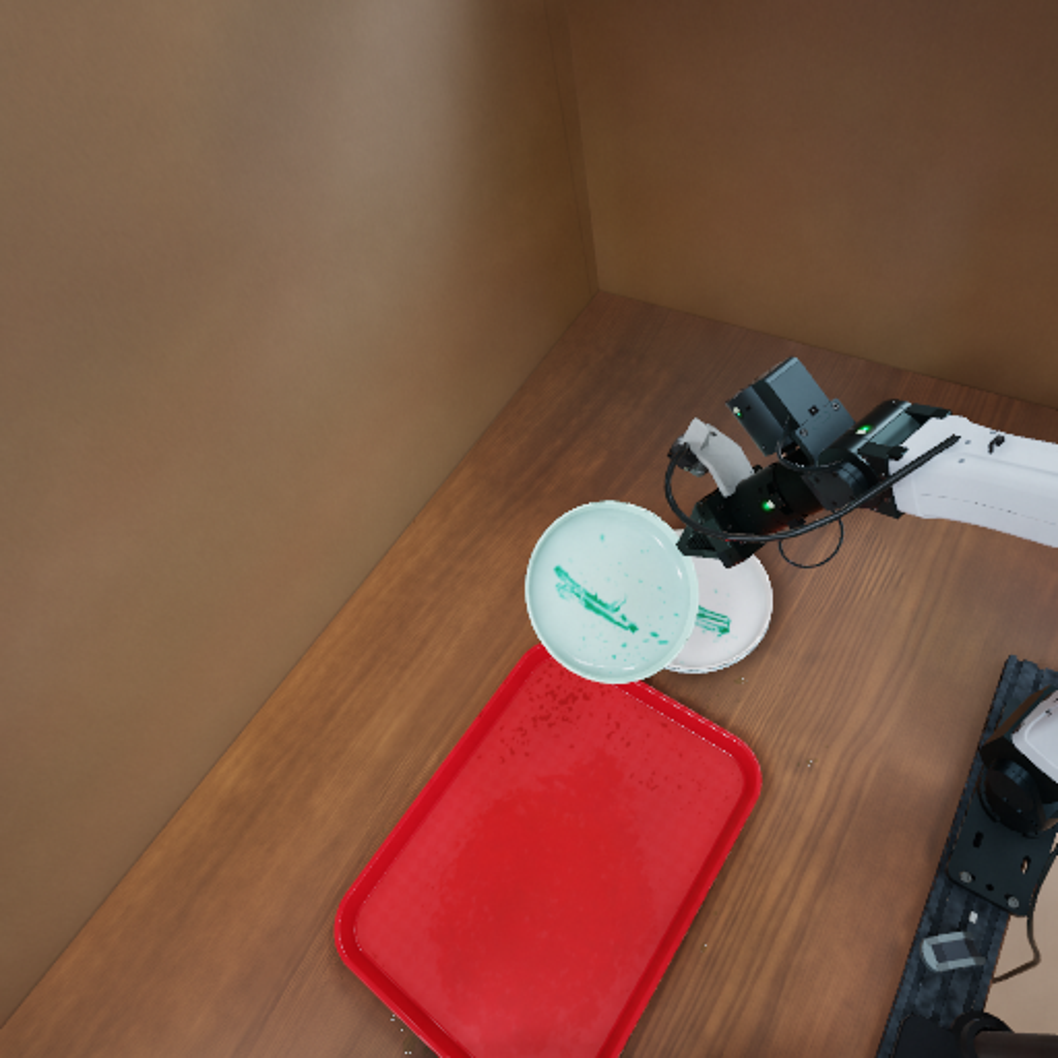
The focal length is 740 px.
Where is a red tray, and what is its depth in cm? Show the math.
Pixel: (569, 945)
Opposite edges: (415, 797), (677, 947)
Apparent span = √((677 − 415)² + (947 − 797)²) = 302 px
Real span ≈ 30.4 cm
Depth = focal length × real span ÷ apparent span = 740 × 30.4 ÷ 302 = 74.5 cm
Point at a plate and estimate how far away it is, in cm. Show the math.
Pixel: (633, 569)
Opposite edges: (611, 502), (611, 683)
Apparent span = 683 − 502 = 181 px
Real span ≈ 18.5 cm
Depth = focal length × real span ÷ apparent span = 740 × 18.5 ÷ 181 = 75.6 cm
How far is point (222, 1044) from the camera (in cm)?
73.1
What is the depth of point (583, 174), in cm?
111.7
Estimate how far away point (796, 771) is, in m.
0.78
